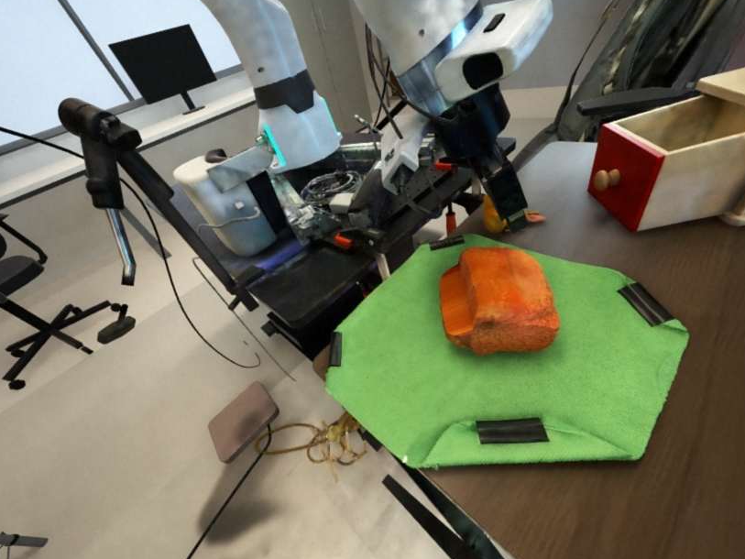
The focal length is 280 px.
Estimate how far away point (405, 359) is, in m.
0.29
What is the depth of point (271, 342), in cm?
136.8
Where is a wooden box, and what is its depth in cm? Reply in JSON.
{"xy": [659, 168], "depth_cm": 28.7}
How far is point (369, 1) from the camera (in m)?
0.23
